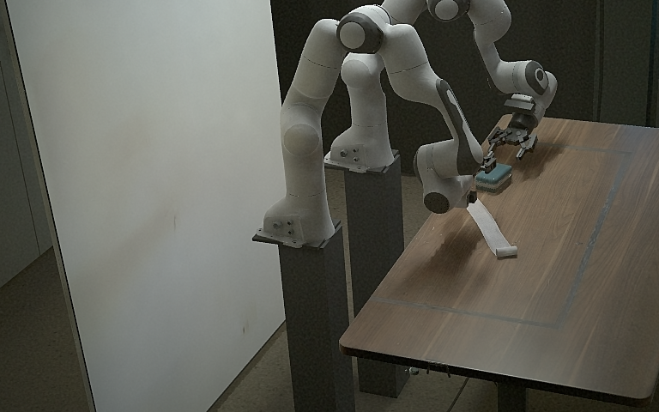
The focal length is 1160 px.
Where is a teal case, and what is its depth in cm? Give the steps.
Position in the image: (481, 178)
Endpoints: (475, 188), (512, 170)
Apparent size = sqrt((512 - 475)^2 + (188 - 170)^2) = 41 px
Real size: about 13.0 cm
Depth = focal length * real size / apparent size = 1160 * 13.0 / 41 = 367.8 cm
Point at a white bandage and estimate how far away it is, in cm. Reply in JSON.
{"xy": [488, 228], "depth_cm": 323.4}
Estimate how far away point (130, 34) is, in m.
3.241
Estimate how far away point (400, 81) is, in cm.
295.0
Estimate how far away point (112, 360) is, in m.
3.360
